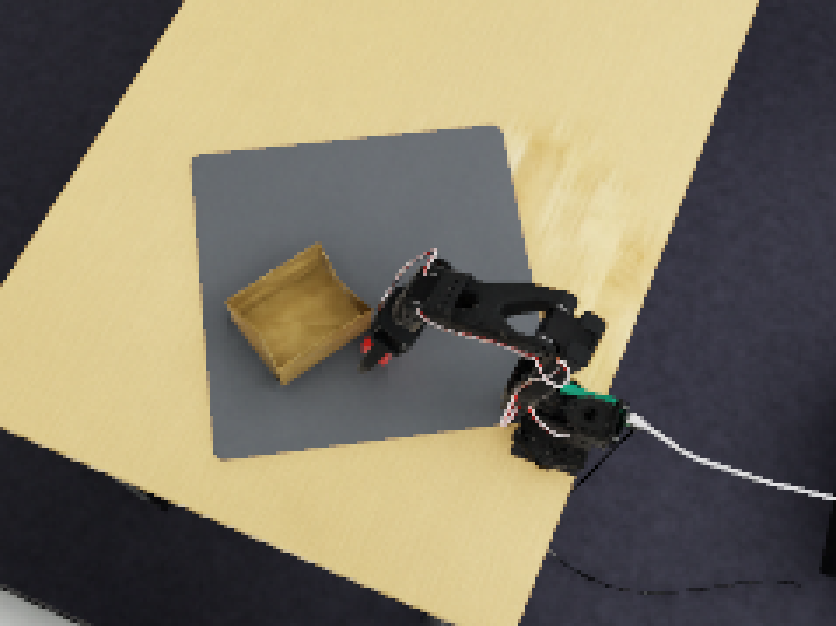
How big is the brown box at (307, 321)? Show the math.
Physical span ≈ 11.6 cm
Endpoints: (273, 269), (328, 352)
Span in the image = √((328 - 273)² + (352 - 269)²) = 100 px
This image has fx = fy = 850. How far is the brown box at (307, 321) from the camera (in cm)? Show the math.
Distance = focal length × physical span / span in the image = 850 × 11.6 / 100 = 98.6 cm
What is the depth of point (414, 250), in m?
1.033
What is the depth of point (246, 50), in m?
1.112
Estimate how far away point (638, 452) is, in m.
1.745
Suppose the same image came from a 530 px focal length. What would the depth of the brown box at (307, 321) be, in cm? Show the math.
Distance = focal length × physical span / span in the image = 530 × 11.6 / 100 = 61.5 cm
